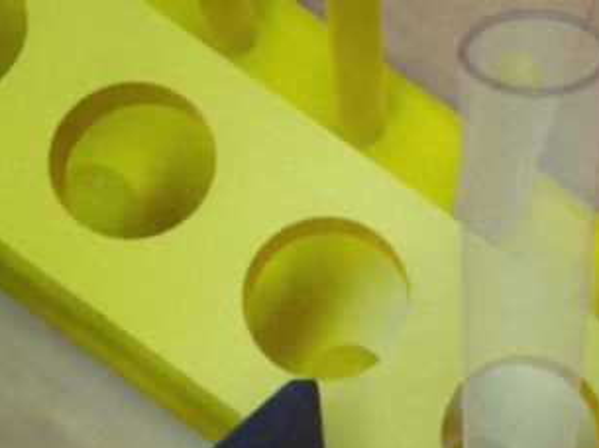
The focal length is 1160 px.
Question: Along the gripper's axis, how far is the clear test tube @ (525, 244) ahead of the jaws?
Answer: 0.9 cm

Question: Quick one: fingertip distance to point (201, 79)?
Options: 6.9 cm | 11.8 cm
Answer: 6.9 cm

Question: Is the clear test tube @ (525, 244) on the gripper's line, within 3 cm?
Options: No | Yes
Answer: Yes

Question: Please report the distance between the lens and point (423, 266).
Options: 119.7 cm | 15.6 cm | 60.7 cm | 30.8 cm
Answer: 15.6 cm

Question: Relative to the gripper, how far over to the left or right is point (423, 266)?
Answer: 1.0 cm left

